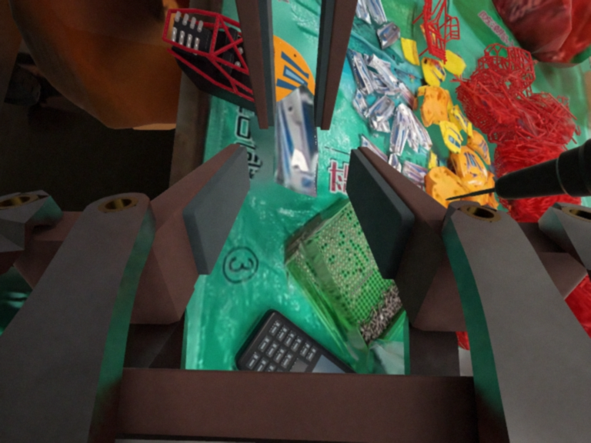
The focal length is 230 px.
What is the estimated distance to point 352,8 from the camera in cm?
8.0

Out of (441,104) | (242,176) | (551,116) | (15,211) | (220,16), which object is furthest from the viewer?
(551,116)

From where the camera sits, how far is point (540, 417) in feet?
0.05

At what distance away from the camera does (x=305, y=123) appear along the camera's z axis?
12.1 centimetres

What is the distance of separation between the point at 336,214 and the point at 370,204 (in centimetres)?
15.7

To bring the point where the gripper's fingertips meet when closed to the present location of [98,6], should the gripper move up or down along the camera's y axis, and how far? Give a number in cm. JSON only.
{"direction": "up", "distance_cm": 30.9}

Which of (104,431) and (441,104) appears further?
(441,104)

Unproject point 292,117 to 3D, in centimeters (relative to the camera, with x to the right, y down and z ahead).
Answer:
(-0.1, -5.5, 12.4)

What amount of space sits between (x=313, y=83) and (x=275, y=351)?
23.9 cm

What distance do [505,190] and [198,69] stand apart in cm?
25.6

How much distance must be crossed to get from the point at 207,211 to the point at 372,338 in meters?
0.23

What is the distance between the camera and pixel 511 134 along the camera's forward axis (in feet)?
1.27

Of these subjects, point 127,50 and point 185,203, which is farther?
point 127,50

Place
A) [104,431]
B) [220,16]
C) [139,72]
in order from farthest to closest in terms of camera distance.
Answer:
[139,72] > [220,16] > [104,431]

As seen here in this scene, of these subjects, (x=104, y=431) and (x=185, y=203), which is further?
(x=185, y=203)

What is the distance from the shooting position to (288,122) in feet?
0.40

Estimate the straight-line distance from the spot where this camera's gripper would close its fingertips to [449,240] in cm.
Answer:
7.9

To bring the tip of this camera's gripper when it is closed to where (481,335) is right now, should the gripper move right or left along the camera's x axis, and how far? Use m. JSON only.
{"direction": "right", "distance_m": 0.017}

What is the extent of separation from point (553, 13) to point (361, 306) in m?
0.67

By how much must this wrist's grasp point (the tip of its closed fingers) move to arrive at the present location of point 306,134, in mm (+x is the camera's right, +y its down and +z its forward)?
(4, -20, 13)

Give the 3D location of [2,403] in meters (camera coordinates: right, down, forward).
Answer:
(-0.020, 0.013, 0.016)

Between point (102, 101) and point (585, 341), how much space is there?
2.286ft

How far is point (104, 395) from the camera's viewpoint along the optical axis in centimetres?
1.8

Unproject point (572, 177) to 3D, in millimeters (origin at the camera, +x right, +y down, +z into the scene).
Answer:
(173, -28, 146)

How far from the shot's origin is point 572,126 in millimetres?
404

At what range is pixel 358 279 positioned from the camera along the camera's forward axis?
0.23m

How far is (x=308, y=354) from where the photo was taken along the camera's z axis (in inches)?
8.21
